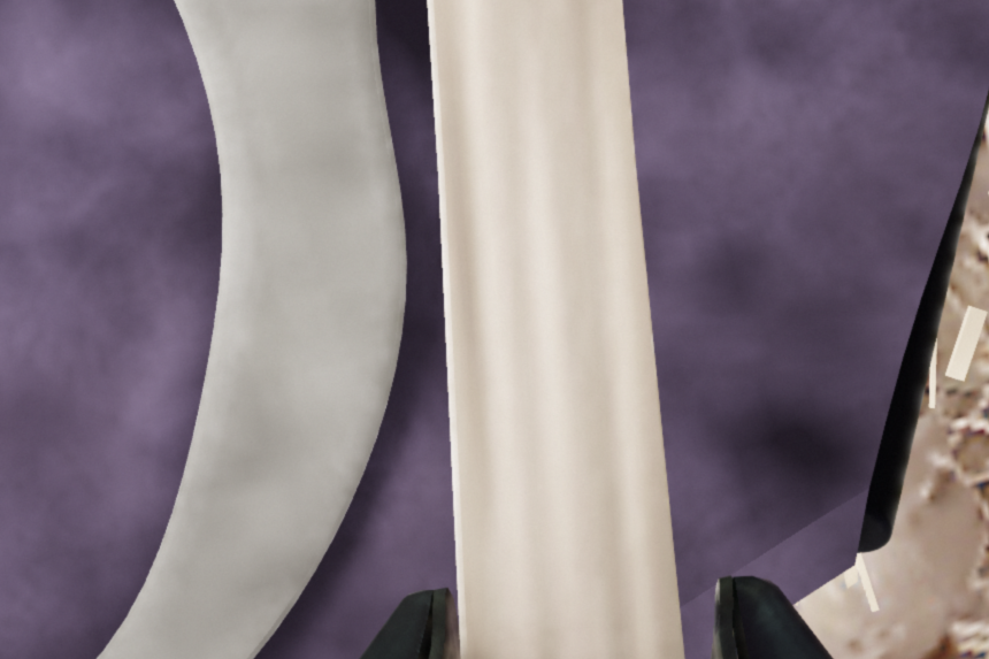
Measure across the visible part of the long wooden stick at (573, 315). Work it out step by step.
Actual span: about 1.3 cm
Edges: (445, 322), (650, 311)
Span in pixels = sqrt((650 - 445)^2 + (322 - 311)^2) = 205 px
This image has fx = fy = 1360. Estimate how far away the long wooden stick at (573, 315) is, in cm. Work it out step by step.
Distance from the camera = focal length * actual span / span in pixels = 1360 * 1.3 / 205 = 8.6 cm
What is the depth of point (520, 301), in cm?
8.2
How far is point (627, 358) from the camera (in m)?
0.084
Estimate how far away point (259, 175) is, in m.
0.195
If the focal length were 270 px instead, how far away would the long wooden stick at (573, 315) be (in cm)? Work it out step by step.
Distance from the camera = focal length * actual span / span in pixels = 270 * 1.3 / 205 = 1.7 cm
